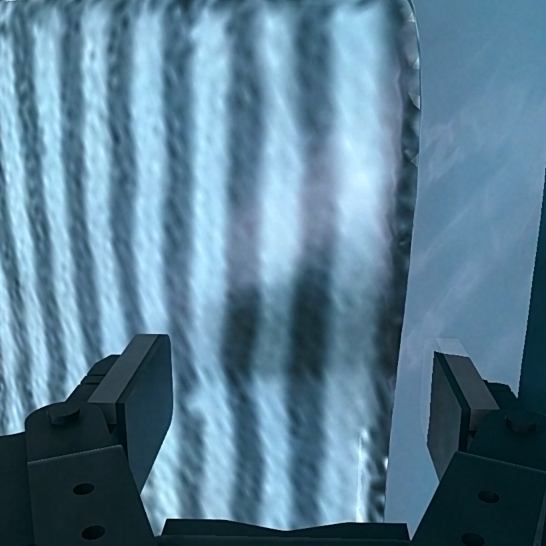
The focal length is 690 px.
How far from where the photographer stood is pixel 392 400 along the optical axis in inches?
5.68

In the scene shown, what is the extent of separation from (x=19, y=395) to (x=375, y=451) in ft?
0.468

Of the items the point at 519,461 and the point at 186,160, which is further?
the point at 186,160

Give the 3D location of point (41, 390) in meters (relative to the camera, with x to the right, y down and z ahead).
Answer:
(-0.076, 0.039, 0.229)

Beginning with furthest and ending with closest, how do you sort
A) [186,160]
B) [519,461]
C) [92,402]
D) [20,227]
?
[20,227], [186,160], [92,402], [519,461]

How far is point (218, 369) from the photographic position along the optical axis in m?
0.173

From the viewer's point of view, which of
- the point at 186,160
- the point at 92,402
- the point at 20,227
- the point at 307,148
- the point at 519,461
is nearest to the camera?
the point at 519,461

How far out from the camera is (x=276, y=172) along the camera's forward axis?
0.145 metres

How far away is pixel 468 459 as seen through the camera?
0.292ft

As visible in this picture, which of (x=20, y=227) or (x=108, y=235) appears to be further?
(x=20, y=227)

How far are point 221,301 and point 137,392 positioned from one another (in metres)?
0.043

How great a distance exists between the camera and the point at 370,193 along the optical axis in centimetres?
13.5

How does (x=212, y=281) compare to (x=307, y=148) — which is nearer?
(x=307, y=148)

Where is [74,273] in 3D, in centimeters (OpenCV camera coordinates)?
(-5.7, 0.0, 19.9)

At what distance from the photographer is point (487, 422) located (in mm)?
109

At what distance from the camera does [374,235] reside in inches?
5.39

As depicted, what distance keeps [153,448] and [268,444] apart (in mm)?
39

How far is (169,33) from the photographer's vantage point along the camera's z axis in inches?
6.17

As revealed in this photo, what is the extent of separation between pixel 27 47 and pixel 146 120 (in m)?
0.053

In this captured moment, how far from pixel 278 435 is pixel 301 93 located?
0.082 metres

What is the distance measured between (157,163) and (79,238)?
41 mm

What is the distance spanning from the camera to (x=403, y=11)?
124 mm

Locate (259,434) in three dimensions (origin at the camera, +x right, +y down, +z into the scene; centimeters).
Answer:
(-0.3, 4.0, 17.2)
